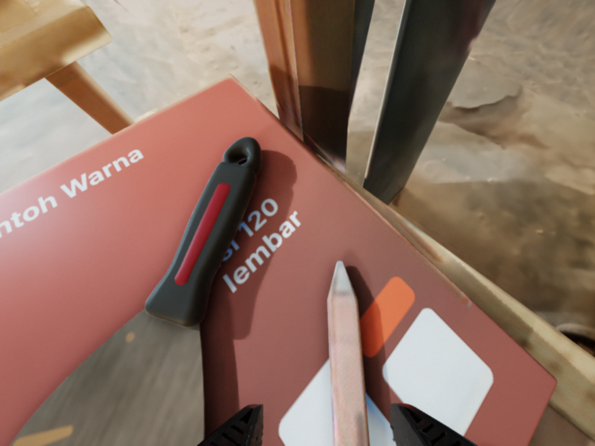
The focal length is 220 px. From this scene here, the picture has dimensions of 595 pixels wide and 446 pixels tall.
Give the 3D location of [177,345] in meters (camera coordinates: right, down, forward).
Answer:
(-0.063, 0.064, 0.115)

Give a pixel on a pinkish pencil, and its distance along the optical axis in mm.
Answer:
(351, 431), 100 mm

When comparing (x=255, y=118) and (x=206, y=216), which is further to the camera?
(x=255, y=118)

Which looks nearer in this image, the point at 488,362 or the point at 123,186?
the point at 488,362

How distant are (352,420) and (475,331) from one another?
0.263 ft

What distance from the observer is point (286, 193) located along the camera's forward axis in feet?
0.504

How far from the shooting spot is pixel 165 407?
0.346ft

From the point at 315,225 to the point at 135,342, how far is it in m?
0.119

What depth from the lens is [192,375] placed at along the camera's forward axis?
11.0cm

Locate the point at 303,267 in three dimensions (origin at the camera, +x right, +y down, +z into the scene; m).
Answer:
(0.004, 0.027, 0.135)

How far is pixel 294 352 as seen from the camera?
0.391 feet

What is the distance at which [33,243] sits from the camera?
0.484 feet

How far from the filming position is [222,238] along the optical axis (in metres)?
0.128

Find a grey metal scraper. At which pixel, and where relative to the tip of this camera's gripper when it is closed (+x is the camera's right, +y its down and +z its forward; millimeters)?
(154,356), offset (-84, 8, 41)

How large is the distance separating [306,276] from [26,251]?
0.612ft

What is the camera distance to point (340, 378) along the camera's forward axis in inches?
4.22

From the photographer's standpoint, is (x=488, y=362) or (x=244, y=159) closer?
(x=488, y=362)

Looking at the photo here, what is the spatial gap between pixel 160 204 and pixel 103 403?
0.112 metres

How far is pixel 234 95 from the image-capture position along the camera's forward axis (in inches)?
7.43
